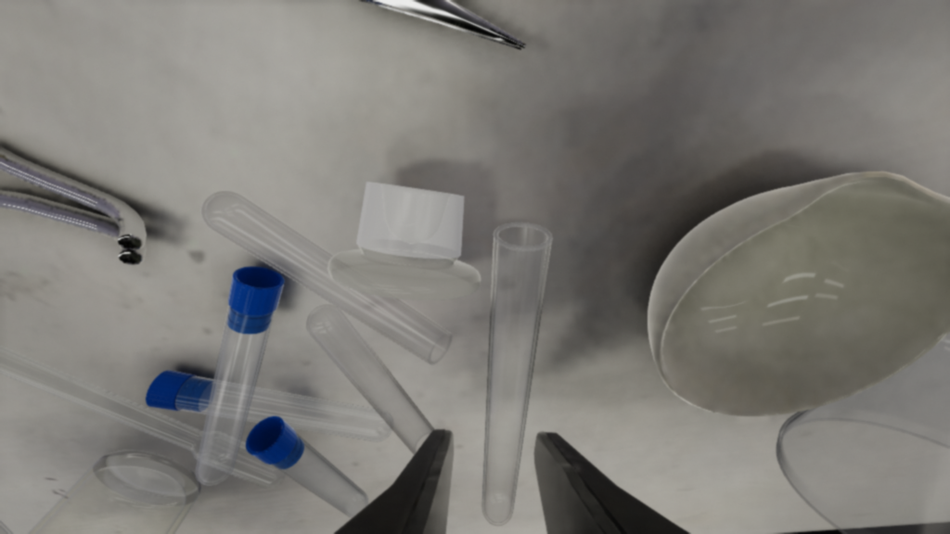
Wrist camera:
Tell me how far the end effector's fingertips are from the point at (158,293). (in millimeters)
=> About 116 millimeters.
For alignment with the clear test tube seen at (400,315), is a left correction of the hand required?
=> Yes.
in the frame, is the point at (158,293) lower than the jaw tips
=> No.
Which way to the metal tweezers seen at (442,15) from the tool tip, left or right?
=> Left.
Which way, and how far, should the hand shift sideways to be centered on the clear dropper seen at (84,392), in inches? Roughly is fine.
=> Left 6 inches.
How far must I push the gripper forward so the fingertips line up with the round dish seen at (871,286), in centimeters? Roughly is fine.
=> About 1 centimeter.
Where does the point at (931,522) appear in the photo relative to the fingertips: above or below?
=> In the photo, the point at (931,522) is below the fingertips.
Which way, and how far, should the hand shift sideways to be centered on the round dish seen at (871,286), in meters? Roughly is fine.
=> Right 0.10 meters.
